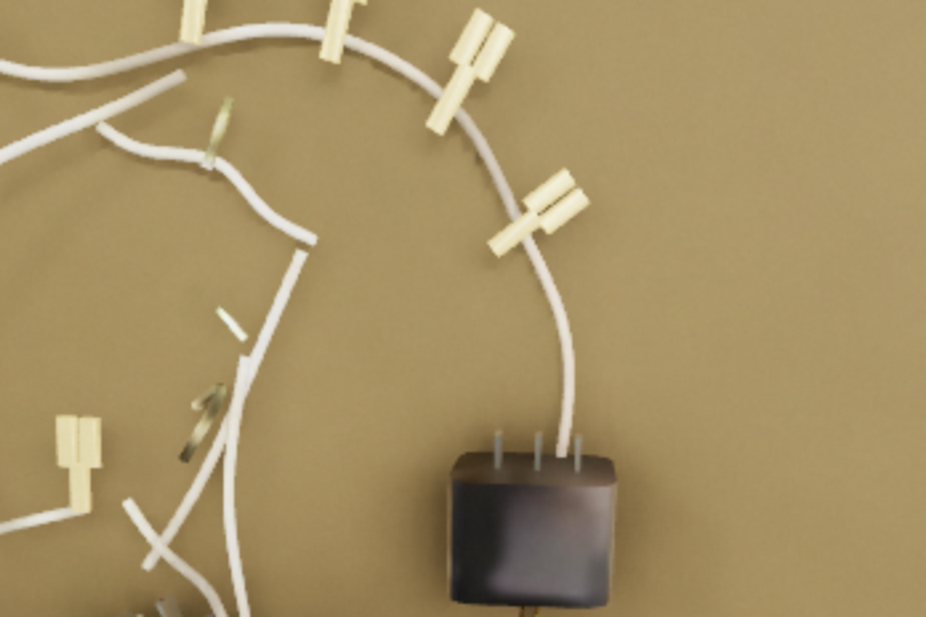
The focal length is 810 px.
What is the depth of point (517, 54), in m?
0.140
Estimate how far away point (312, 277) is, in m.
0.147
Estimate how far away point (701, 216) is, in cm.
14.5
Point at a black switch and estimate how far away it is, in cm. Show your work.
Pixel: (538, 543)
Edge pixels: (447, 516), (614, 522)
Apparent size = √((614 − 447)² + (522 − 516)²) = 167 px
Actual size ≈ 2.8 cm
Depth = focal length × actual size / apparent size = 810 × 2.8 / 167 = 13.6 cm
